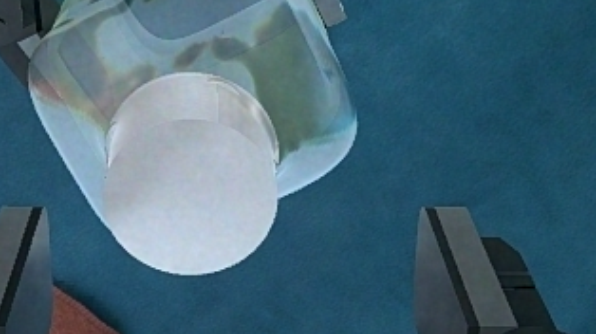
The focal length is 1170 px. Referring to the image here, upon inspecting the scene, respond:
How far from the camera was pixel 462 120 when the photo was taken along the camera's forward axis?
15.15 inches

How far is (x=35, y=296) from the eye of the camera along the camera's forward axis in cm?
17.5

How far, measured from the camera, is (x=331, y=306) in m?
0.41

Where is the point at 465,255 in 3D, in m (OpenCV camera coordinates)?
(0.024, 0.013, 0.173)

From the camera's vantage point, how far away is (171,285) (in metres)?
0.40

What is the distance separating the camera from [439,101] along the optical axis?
1.251 feet

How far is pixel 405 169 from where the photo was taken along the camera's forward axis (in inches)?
15.40

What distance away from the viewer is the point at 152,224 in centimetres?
20.3

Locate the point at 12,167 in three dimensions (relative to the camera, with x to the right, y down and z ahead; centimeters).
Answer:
(-9.4, 0.0, 37.9)

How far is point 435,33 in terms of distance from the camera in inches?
14.59

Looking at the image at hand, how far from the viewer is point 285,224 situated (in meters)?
0.40
